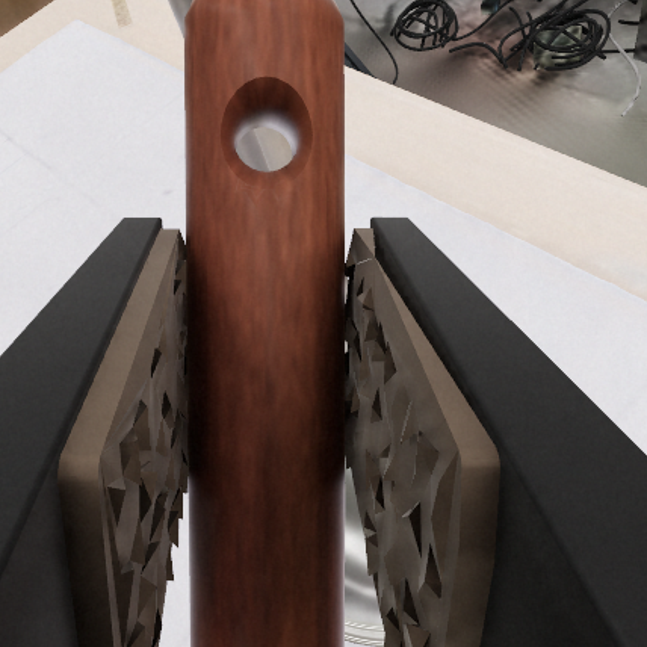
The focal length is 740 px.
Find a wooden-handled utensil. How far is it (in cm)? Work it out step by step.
Pixel: (247, 27)
Edges: (187, 440), (344, 440)
Size in the image = 344 - 187 = 157 px
Actual size: about 1.6 cm
Distance from the camera = focal length * actual size / size in the image = 740 * 1.6 / 157 = 7.5 cm
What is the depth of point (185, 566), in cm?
35.1
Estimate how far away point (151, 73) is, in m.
0.606
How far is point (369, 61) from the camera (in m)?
1.635
